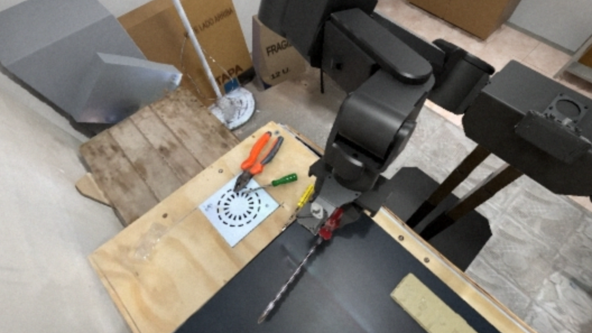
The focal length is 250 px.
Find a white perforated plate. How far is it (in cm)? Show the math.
Location: (230, 209)
Edges: (215, 227), (258, 189)
Apparent size = sqrt((258 - 215)**2 + (227 - 189)**2) = 57 px
Real size ~ 14.4 cm
Distance from the camera = focal length * real size / apparent size = 250 * 14.4 / 57 = 63.2 cm
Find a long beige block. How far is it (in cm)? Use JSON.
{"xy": [450, 329], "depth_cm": 35.5}
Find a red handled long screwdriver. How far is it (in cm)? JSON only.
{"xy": [338, 212], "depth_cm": 38.3}
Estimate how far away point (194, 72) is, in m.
1.76
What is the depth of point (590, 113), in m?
0.43
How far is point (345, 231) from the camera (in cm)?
44.3
